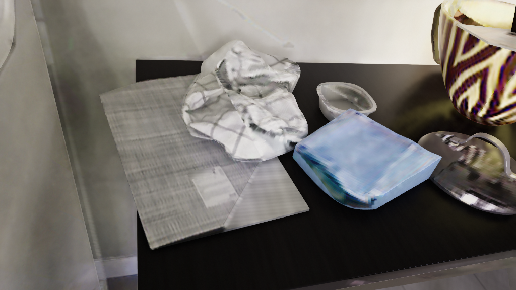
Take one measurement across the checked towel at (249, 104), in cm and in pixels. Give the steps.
Actual span ≈ 18.9 cm
Edges: (195, 83), (308, 127)
Apparent span = sqrt((308 - 195)^2 + (127 - 83)^2) = 121 px
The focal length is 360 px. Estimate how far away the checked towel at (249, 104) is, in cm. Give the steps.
Distance = focal length * actual span / apparent span = 360 * 18.9 / 121 = 56.2 cm
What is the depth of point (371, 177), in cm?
46.3
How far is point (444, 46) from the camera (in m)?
0.623
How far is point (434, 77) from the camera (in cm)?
79.6
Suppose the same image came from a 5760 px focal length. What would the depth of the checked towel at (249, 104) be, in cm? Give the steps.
Distance = focal length * actual span / apparent span = 5760 * 18.9 / 121 = 899.7 cm
